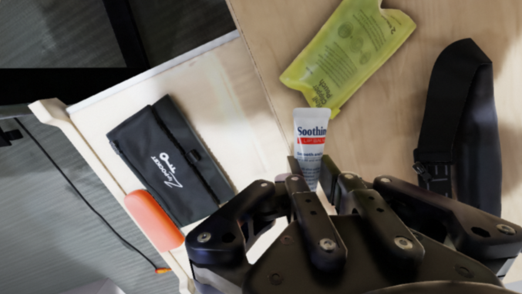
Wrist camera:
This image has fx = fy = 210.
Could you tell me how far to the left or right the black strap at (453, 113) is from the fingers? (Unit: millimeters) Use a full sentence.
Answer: The lateral move that lines the hand up with the black strap at (453, 113) is 120 mm to the right.
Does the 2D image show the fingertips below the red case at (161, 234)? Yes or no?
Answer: No.
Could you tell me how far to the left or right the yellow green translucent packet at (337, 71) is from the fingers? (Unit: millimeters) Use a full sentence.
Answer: The lateral move that lines the hand up with the yellow green translucent packet at (337, 71) is 25 mm to the right.
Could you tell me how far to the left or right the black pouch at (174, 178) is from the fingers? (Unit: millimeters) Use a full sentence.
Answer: The lateral move that lines the hand up with the black pouch at (174, 178) is 159 mm to the left.
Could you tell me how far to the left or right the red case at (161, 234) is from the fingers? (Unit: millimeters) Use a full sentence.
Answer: The lateral move that lines the hand up with the red case at (161, 234) is 198 mm to the left.
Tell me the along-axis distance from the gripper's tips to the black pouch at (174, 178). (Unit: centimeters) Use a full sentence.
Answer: The fingertips would draw level with the black pouch at (174, 178) after a forward move of 11.0 cm.
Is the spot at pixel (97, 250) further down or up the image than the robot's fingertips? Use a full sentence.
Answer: In the image, the spot at pixel (97, 250) appears further down.
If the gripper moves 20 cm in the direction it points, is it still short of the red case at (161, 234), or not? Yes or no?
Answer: No.
